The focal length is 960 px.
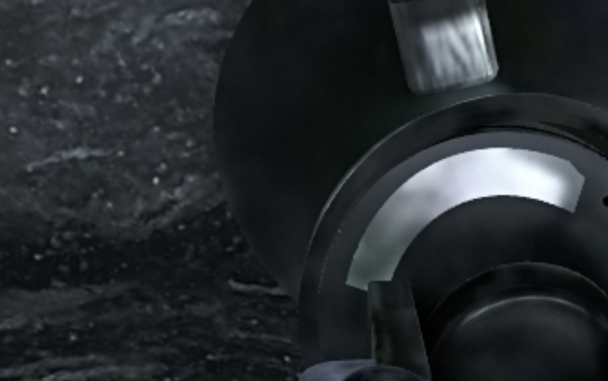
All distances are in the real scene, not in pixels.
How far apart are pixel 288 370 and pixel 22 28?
0.528ft

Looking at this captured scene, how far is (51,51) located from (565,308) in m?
0.245

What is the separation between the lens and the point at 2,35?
343 mm

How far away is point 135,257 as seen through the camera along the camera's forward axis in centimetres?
36.5

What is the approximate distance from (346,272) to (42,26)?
20.6cm

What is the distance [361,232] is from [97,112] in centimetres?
19.8

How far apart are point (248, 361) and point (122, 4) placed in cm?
14.3

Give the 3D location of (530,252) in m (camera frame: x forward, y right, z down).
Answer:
(0.173, 0.041, 0.011)

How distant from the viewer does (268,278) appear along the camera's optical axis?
1.199ft

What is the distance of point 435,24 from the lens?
191 millimetres

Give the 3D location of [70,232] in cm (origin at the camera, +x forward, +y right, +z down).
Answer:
(36.3, -8.7, 1.6)

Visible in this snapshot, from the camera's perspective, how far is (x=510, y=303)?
5.78 inches

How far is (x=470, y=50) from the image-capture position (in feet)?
0.632

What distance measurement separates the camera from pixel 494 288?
0.148m

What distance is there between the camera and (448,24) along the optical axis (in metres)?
0.191

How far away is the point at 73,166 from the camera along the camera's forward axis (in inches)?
14.01

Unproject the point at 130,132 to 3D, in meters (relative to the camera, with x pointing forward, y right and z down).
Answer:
(0.351, -0.063, -0.021)
